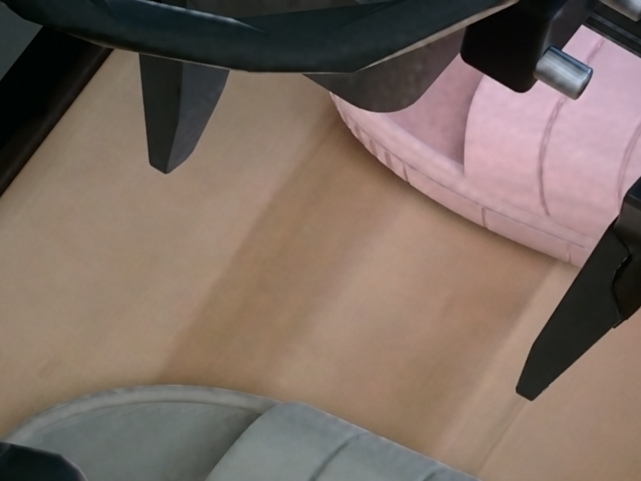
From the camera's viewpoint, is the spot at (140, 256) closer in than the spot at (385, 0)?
Nope.
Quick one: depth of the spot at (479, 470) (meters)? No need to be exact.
0.63 metres.
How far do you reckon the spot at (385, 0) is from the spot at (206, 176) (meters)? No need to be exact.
0.33 metres.
